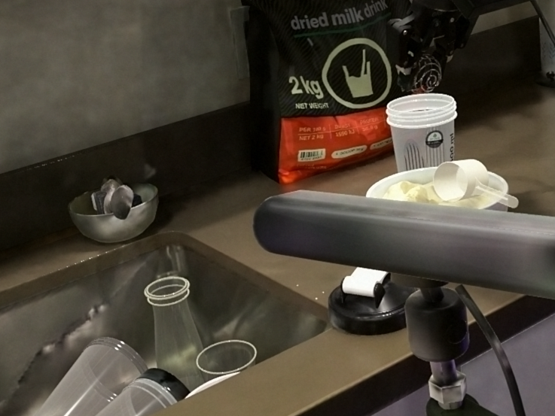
* **depth to the white scoop seen at (x=462, y=179):** 103.4 cm
* **the smaller shaker cup seen at (x=431, y=147) depth:** 113.4 cm
* **the spot at (x=192, y=112) distance from lens:** 137.1 cm
* **the spot at (x=92, y=229) z distance from camera:** 117.3 cm
* **shallower of the spot at (x=419, y=392) and the spot at (x=264, y=247):** the spot at (x=264, y=247)
* **distance from camera to the spot at (x=517, y=92):** 162.8 cm
